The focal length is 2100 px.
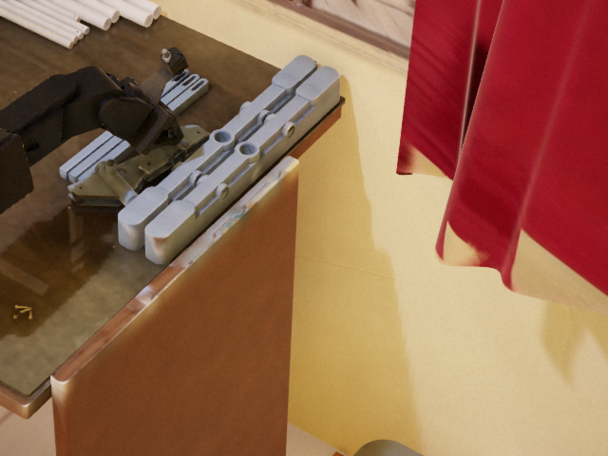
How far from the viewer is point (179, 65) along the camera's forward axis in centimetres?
278.4

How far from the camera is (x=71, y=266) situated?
9.066 ft

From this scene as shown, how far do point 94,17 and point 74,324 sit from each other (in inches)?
24.10

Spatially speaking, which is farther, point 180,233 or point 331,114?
point 331,114

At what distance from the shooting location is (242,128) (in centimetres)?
290.8

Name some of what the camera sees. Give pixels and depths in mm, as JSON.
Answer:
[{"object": "gray flat bar", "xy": [87, 161], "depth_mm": 2889}, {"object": "gray base bar", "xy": [282, 128], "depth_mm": 2915}, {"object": "thick white tube", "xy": [87, 13], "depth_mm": 3122}, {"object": "white rod", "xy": [64, 32], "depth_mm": 3097}]

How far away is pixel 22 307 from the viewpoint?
8.862 ft

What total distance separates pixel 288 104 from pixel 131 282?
0.376m

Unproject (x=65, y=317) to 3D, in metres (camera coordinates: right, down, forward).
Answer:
(-0.307, 0.115, 2.696)

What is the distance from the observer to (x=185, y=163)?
2.849 m

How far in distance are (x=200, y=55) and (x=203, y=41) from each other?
34mm

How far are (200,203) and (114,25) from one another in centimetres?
45.6

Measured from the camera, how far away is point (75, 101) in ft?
8.798

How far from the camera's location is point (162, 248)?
2.751 m

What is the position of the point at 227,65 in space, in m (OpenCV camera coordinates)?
(-0.112, -0.239, 3.076)

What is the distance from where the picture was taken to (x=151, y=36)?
3.118 metres

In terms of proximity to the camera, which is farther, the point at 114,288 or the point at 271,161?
the point at 271,161
